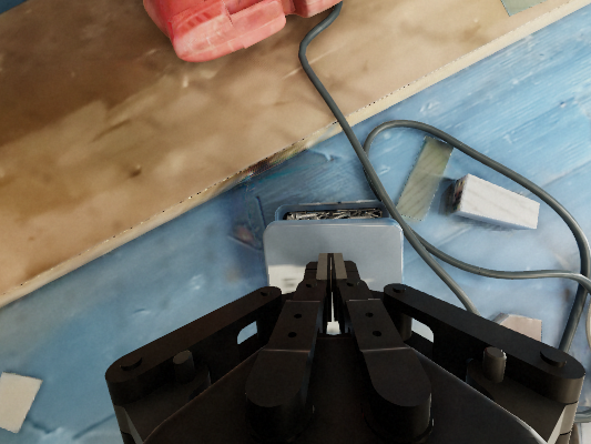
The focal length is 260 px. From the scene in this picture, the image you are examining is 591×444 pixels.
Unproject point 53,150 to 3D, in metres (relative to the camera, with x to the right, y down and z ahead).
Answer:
(-0.206, -0.061, 0.246)

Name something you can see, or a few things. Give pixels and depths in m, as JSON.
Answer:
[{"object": "dark grey cord", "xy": [377, 185], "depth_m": 0.193}, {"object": "long white block", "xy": [513, 214], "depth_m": 0.188}, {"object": "beige card scrap", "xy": [16, 396], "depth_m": 0.250}, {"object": "grey-green strip", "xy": [415, 192], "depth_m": 0.219}]

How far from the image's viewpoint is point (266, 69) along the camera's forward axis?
0.743ft

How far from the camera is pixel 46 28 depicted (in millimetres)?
261

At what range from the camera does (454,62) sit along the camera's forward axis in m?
0.206

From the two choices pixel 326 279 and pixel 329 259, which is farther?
pixel 329 259

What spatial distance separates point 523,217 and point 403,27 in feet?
0.601

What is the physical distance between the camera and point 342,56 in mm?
218

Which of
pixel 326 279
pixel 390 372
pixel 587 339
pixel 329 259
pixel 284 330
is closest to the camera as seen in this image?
pixel 390 372

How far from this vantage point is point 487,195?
193mm

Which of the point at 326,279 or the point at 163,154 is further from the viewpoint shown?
the point at 163,154

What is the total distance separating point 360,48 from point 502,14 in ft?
0.392

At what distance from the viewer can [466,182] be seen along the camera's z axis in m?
0.197

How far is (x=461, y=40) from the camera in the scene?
20.5 cm

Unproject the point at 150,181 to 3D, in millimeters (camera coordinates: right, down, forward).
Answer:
(-119, -33, 230)

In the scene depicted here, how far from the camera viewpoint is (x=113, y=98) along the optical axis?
0.798 feet

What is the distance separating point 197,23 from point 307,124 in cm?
9.9

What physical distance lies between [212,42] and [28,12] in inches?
8.31
